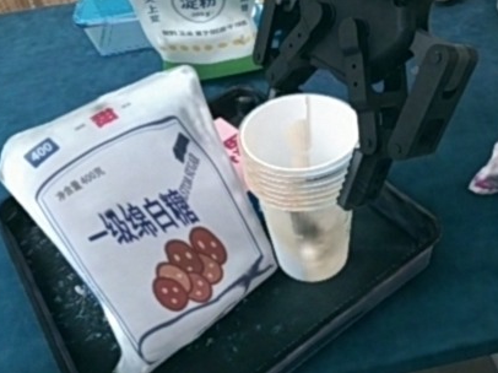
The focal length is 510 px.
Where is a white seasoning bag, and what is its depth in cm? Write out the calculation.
Pixel: (172, 241)
Opposite edges: (85, 105), (214, 322)
Size in pixels = sqrt((214 - 85)^2 + (322 - 105)^2) = 252 px
Real size ≈ 16.9 cm
Depth = focal length * real size / size in pixels = 510 * 16.9 / 252 = 34.2 cm
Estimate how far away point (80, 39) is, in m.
0.75
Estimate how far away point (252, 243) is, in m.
0.38
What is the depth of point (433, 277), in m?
0.40
